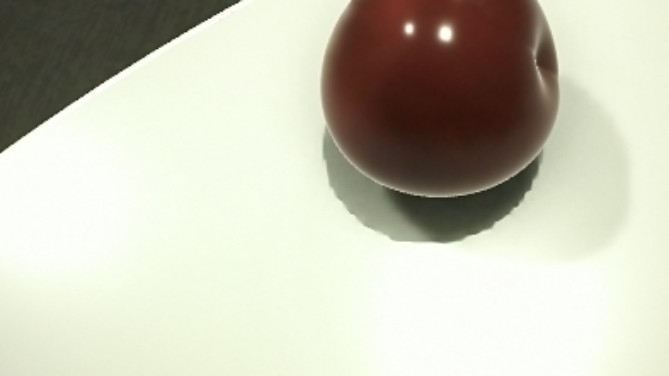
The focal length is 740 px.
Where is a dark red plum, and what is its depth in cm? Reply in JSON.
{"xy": [429, 38], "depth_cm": 14.0}
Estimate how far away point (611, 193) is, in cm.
18.1
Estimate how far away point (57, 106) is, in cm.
105.6
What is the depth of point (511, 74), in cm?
14.3
